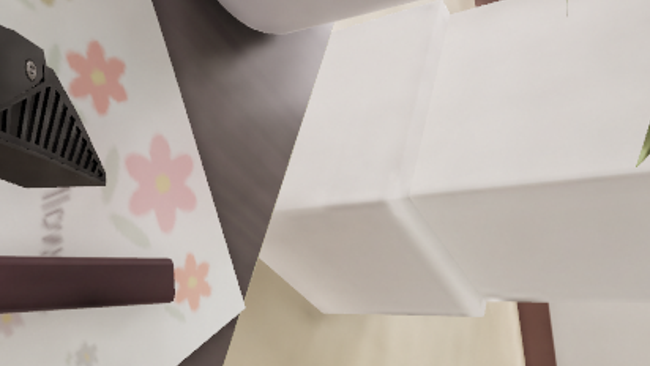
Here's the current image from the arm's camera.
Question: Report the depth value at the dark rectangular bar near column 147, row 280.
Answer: Somewhere near 26.1cm.

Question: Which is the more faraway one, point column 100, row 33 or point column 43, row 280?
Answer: Point column 100, row 33 is more distant.

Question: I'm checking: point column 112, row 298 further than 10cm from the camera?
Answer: Yes

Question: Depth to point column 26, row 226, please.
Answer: Approximately 23.3cm.

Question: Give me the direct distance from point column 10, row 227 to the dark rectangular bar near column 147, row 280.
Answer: About 5.9cm, straight-line.

